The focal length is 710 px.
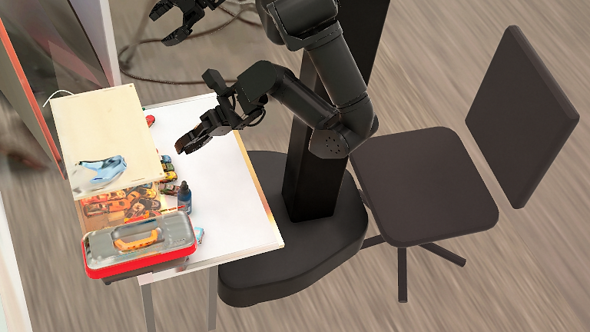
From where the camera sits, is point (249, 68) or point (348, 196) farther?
point (348, 196)

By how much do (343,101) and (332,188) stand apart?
89.1cm

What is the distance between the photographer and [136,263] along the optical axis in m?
1.763

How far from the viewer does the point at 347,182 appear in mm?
2664

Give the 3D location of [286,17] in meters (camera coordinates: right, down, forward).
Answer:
(-0.017, -0.313, 1.490)

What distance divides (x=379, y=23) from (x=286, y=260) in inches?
37.15

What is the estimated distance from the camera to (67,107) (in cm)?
184.9

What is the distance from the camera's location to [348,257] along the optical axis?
2597mm

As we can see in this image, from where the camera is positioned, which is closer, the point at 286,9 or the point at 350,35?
the point at 286,9

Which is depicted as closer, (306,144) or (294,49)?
(294,49)

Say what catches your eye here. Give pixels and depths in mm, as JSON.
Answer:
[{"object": "blue cloth", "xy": [116, 166], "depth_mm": 1726}, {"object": "wooden shelf", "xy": [90, 127], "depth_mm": 1816}]

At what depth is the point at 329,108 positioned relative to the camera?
168.2cm

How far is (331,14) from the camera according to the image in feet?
4.931

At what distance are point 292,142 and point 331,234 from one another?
1.291 feet

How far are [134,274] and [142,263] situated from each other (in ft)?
0.266

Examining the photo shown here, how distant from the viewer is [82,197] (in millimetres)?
1693

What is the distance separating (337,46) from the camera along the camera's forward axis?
1.517 m

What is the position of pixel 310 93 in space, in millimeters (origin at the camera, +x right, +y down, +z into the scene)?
(38, -175, 1705)
